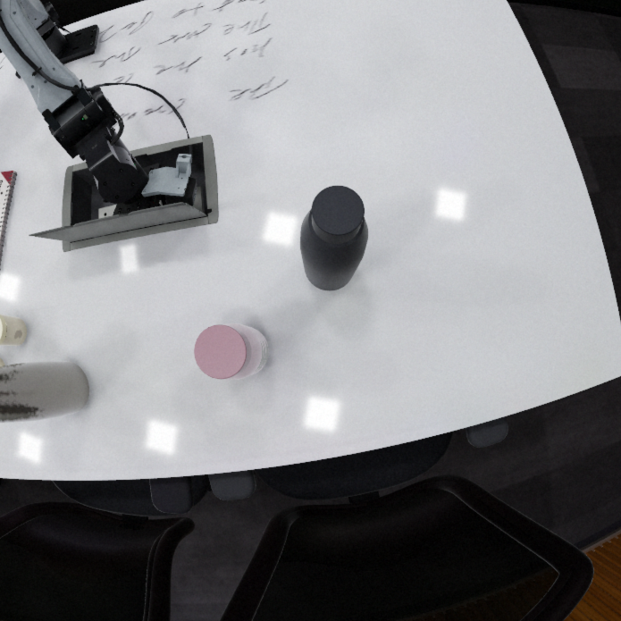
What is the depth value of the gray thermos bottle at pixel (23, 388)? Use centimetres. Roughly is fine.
43

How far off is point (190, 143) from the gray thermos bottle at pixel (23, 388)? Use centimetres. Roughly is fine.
44

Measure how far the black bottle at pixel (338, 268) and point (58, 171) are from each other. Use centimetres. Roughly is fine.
55

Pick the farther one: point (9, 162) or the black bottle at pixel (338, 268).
point (9, 162)

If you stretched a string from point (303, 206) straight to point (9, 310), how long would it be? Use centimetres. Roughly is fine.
54

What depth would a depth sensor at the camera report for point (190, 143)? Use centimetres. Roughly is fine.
62

